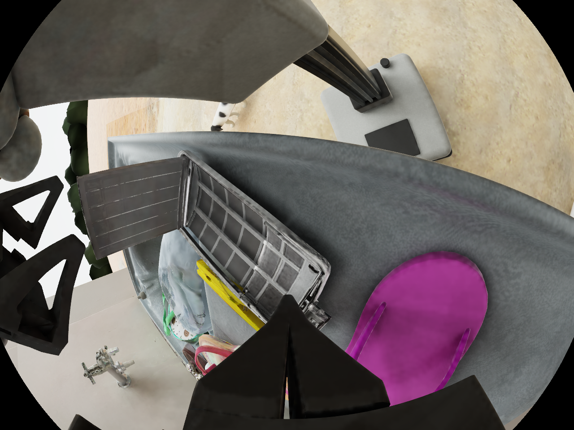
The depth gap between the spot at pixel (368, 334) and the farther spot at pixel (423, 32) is 54.5 centimeters.
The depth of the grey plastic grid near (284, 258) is 13.3 centimeters.
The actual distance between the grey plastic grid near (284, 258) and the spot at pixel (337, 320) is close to 5.5 centimeters.
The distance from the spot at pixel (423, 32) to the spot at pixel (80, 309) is 192.8 centimeters.
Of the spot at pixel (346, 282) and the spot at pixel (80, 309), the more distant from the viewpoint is the spot at pixel (80, 309).
